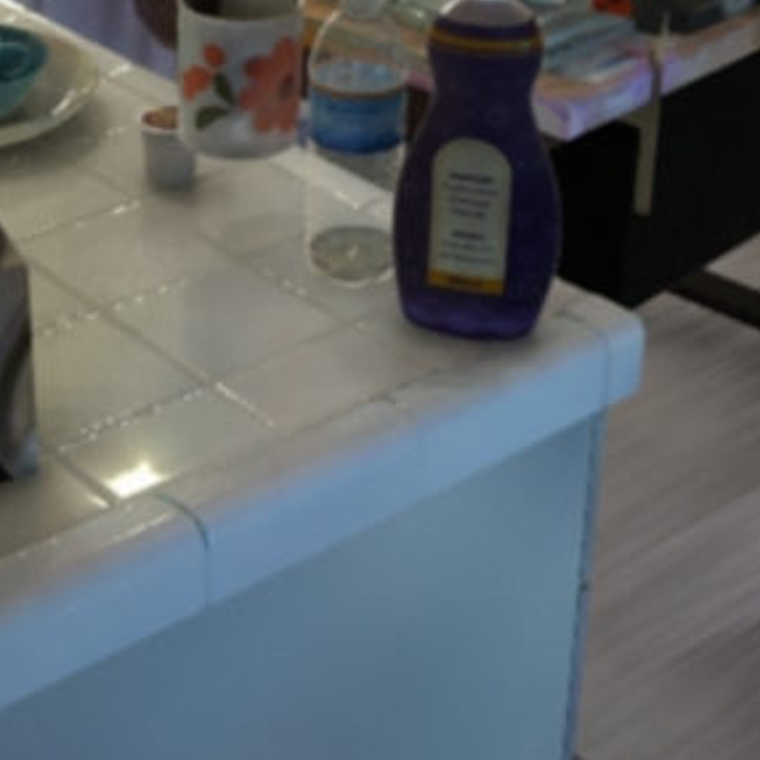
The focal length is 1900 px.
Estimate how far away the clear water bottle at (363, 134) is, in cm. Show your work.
True span ≈ 6.1 cm
Edge pixels: (308, 133), (405, 135)
Apparent span = √((405 - 308)² + (135 - 133)²) = 97 px
Depth = focal length · true span / apparent span = 1900 · 6.1 / 97 = 119.5 cm
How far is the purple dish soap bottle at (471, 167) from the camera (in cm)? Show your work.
True span ≈ 9.0 cm
Edge pixels: (401, 167), (552, 167)
Apparent span = 552 - 401 = 151 px
Depth = focal length · true span / apparent span = 1900 · 9.0 / 151 = 113.2 cm
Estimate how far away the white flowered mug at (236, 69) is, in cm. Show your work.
True span ≈ 8.0 cm
Edge pixels: (178, 69), (299, 69)
Apparent span = 299 - 178 = 121 px
Depth = focal length · true span / apparent span = 1900 · 8.0 / 121 = 125.6 cm
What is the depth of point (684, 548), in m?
2.49
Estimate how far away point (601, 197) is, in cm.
203.0
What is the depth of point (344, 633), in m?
1.11
